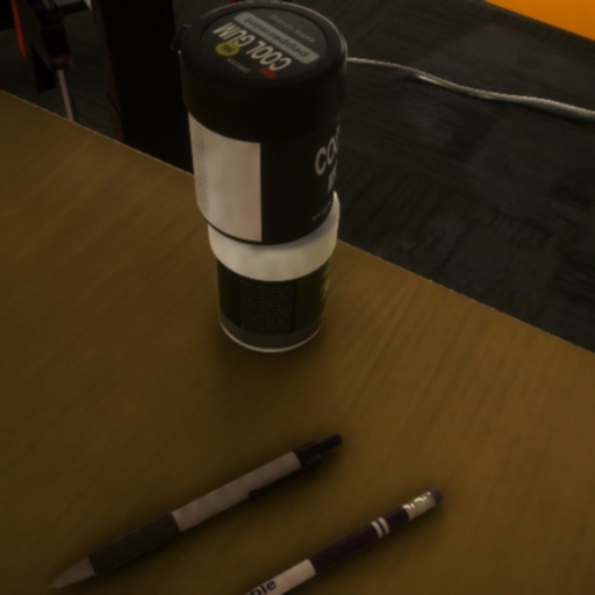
- point <183, 444> distance to camera (cm): 38.6
- the writing utensil near <373, 530> depth from viewpoint (cm): 35.3
- distance camera to the round jar near <256, 317> (cm): 39.8
